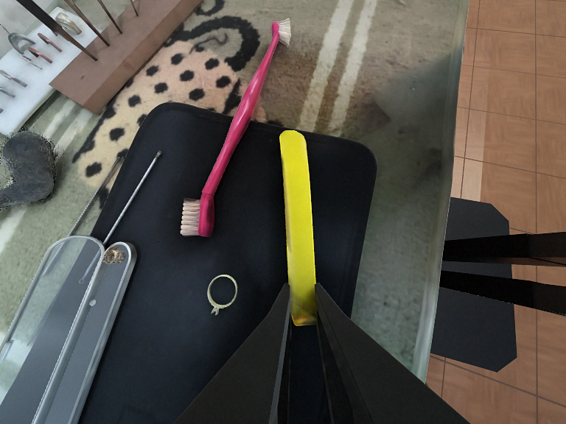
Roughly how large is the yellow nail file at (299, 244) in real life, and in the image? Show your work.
Physical span ≈ 12.8 cm
Edges: (292, 130), (304, 325)
Span in pixels = √((304 - 292)² + (325 - 130)²) = 195 px
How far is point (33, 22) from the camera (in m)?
0.221
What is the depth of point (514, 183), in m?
0.955
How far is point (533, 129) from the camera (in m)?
1.021
